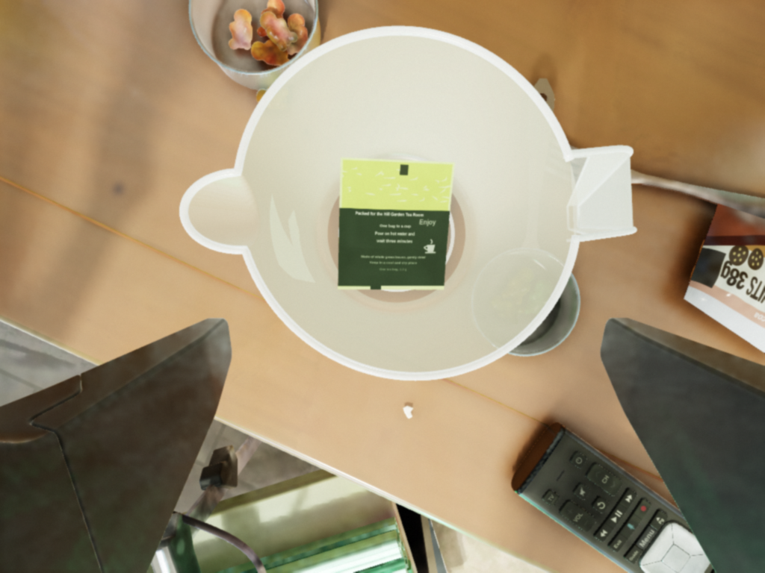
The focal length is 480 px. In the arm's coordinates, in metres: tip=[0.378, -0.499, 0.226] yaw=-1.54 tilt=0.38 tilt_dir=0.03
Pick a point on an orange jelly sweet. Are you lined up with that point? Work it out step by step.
Orange jelly sweet: pixel (276, 30)
Spot straight below the gripper: (393, 301)
Offset right in the picture: about -0.068 m
Offset up in the picture: about 0.159 m
Picture right, in the arm's axes = (cos(yaw), sin(yaw)) = (cos(-1.54), sin(-1.54)) = (0.031, -1.000)
Picture up, in the arm's axes = (-sin(yaw), cos(yaw)) = (1.000, 0.031)
Move = offset right * picture right + offset up * picture up = -0.068 * (0.031, -1.000) + 0.159 * (1.000, 0.031) = (0.157, 0.073) m
Goal = tip + move = (0.378, -0.499) + (0.157, 0.073) = (0.535, -0.426) m
Distance to move = sqrt(0.157^2 + 0.073^2) = 0.173 m
Lined up (within 0.02 m)? 0.173 >= 0.02, so no
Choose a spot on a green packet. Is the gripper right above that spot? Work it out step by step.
Green packet: pixel (384, 233)
Spot straight below the gripper: (393, 301)
Offset right in the picture: about -0.006 m
Offset up in the picture: about 0.040 m
Picture right, in the arm's axes = (cos(yaw), sin(yaw)) = (cos(-1.54), sin(-1.54)) = (0.031, -1.000)
Picture up, in the arm's axes = (-sin(yaw), cos(yaw)) = (1.000, 0.031)
Move = offset right * picture right + offset up * picture up = -0.006 * (0.031, -1.000) + 0.040 * (1.000, 0.031) = (0.040, 0.007) m
Goal = tip + move = (0.378, -0.499) + (0.040, 0.007) = (0.418, -0.492) m
Distance to move = sqrt(0.040^2 + 0.007^2) = 0.041 m
Lined up (within 0.02 m)? 0.041 >= 0.02, so no
